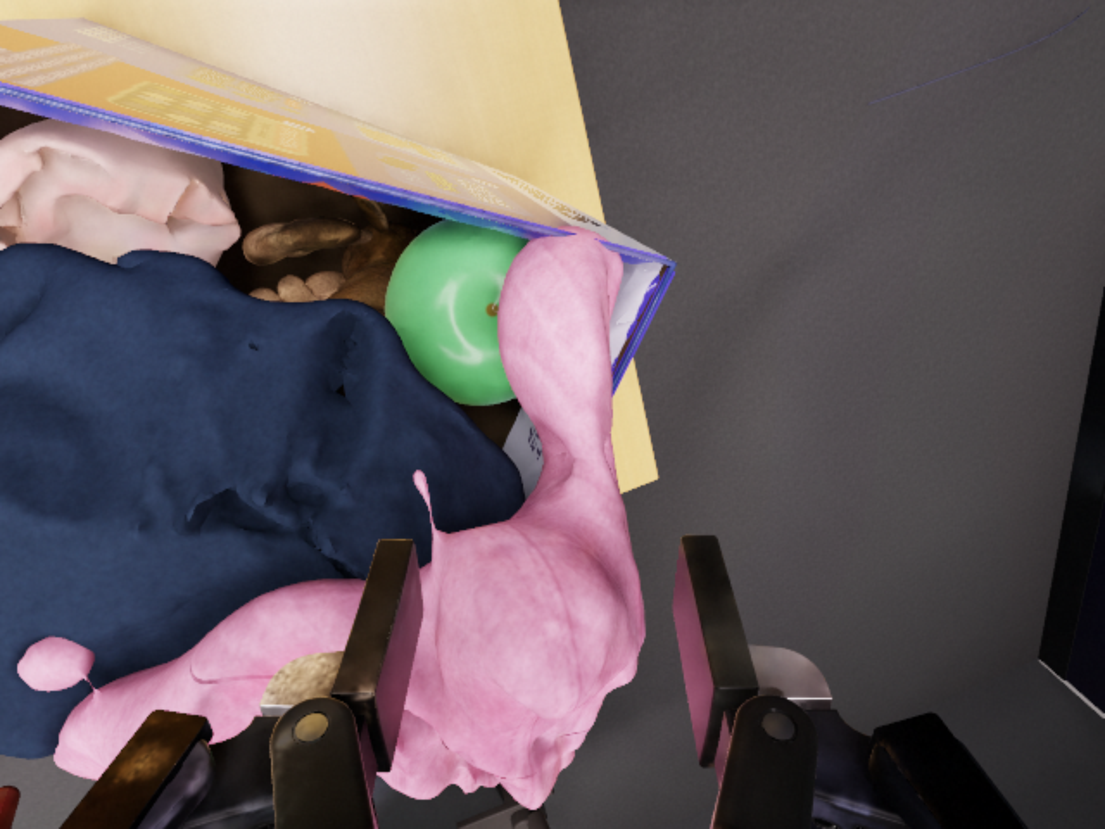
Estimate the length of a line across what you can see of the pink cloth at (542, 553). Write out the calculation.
Physical size ≈ 17.2 cm
Edge pixels: (493, 787), (607, 249)
Size in the image = √((607 − 493)² + (787 − 249)²) = 550 px
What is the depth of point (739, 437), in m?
1.611
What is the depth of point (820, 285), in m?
1.482
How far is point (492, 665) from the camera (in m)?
0.179
